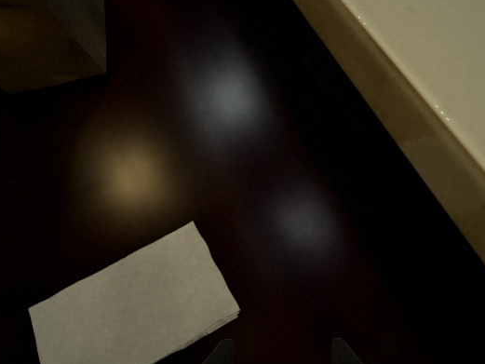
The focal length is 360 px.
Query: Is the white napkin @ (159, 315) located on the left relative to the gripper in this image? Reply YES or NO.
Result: YES
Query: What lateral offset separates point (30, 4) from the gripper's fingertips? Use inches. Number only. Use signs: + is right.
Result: -9.5
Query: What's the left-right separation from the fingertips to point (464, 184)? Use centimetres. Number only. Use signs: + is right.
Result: +6.2
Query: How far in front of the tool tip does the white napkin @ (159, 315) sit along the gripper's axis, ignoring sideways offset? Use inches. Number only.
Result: 6.1
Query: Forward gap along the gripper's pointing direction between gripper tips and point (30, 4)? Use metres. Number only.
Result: 0.274
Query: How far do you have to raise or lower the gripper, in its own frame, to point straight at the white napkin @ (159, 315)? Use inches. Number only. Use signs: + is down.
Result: +4.4
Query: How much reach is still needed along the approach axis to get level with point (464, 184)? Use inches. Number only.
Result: 0.9
